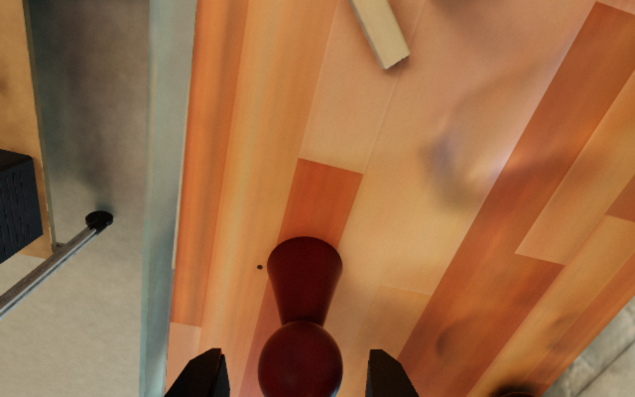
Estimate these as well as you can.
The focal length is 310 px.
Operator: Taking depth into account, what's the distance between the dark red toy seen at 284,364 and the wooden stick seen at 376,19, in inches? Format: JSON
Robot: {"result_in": 5}
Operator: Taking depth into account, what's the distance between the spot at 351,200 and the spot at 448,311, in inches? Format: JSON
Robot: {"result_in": 4}
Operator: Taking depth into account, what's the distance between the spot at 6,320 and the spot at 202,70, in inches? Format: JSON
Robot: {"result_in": 49}
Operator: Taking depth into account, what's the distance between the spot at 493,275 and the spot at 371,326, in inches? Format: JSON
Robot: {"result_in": 3}
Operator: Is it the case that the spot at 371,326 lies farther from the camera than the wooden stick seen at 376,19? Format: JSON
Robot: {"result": true}
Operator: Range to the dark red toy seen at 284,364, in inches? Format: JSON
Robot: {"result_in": 4}
